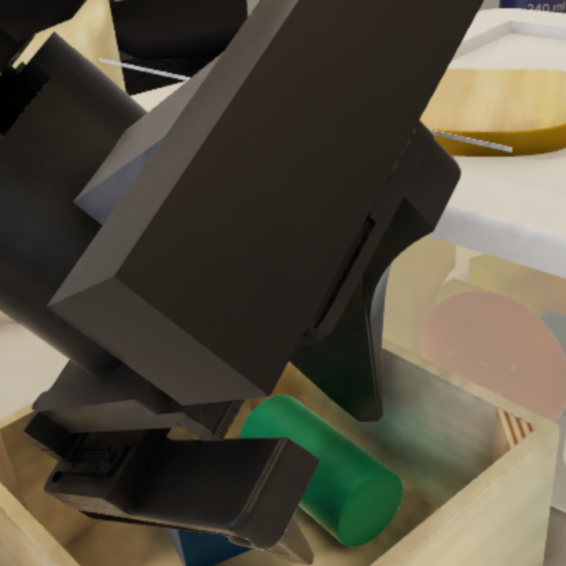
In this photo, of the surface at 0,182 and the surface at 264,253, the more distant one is the surface at 0,182.
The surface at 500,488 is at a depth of 23 cm.
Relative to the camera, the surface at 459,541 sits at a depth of 22 cm.
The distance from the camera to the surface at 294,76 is 12 cm.
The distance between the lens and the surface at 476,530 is 23 cm.
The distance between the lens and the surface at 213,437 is 17 cm.
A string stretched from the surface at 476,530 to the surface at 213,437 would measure 10 cm.
